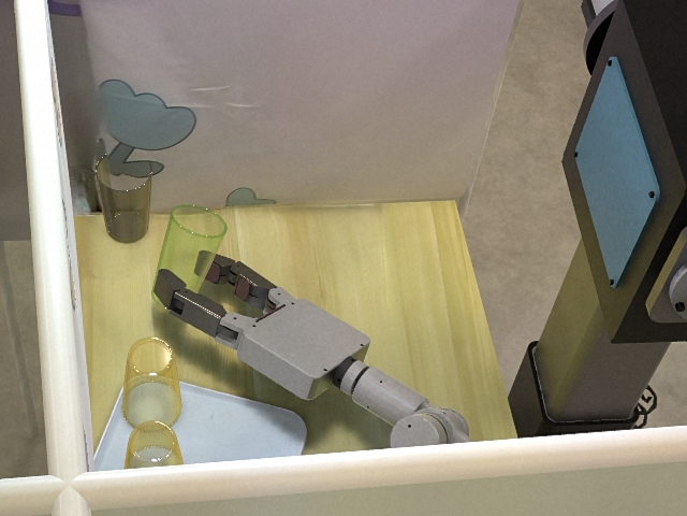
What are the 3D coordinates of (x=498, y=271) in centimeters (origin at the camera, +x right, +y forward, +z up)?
(35.7, 291.4, -3.1)

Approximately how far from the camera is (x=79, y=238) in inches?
76.19

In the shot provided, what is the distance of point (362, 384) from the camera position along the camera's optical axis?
167.2 centimetres

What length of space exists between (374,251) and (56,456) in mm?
1393

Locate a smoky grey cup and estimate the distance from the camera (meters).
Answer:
(128, 219), 1.882 meters

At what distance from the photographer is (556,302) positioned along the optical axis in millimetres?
1732

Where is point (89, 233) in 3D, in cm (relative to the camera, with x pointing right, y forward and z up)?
(-38.9, 194.2, 3.7)

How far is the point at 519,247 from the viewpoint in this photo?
2.96 meters

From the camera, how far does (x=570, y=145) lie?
1600 millimetres

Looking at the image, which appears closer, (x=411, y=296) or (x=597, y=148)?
(x=597, y=148)

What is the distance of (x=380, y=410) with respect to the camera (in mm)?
1665

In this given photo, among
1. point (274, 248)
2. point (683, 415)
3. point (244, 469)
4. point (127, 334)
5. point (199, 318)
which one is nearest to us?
point (244, 469)

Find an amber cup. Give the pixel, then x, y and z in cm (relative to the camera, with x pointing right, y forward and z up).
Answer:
[144, 384], at (-26.0, 165.2, -16.5)

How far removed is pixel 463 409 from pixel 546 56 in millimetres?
1749

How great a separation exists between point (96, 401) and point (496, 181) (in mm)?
1541

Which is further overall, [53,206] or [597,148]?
[597,148]

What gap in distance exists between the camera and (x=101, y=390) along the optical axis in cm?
178.1

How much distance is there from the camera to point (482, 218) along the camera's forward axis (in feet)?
9.85

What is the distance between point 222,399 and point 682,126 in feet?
2.57
